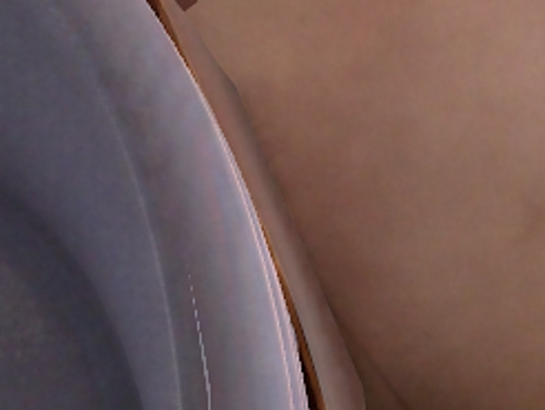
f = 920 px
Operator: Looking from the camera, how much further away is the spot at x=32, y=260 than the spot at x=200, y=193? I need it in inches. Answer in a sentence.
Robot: From the camera, the spot at x=32, y=260 is more distant than the spot at x=200, y=193 by 5.4in.
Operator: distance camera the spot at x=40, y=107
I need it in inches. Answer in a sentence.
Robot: In this image, the depth of the spot at x=40, y=107 is roughly 8.5in.
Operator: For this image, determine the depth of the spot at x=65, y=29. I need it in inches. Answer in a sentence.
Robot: The picture puts the spot at x=65, y=29 at a depth of 6.4in.
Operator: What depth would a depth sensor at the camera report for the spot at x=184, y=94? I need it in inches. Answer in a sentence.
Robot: The spot at x=184, y=94 appears at a camera distance of 6.0in.
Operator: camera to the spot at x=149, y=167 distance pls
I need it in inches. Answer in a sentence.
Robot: The distance from the camera to the spot at x=149, y=167 is 5.8in.
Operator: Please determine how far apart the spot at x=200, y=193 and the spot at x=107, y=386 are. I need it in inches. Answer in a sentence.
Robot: The actual distance between the spot at x=200, y=193 and the spot at x=107, y=386 is close to 5.3in.
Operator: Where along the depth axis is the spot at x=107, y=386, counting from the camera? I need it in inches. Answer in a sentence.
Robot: The estimated depth of the spot at x=107, y=386 from the camera is 10.3in.
